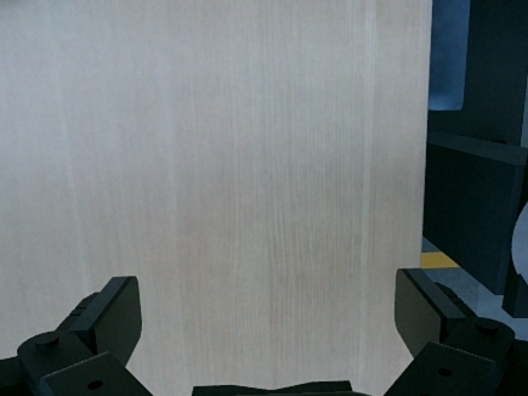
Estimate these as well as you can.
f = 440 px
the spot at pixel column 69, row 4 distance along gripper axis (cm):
27.6
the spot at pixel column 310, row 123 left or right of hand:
right
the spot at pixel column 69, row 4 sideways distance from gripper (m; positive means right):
-0.168
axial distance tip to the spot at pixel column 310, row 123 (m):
0.279
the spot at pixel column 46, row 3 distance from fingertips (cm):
36.5
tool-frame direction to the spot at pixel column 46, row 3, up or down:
up
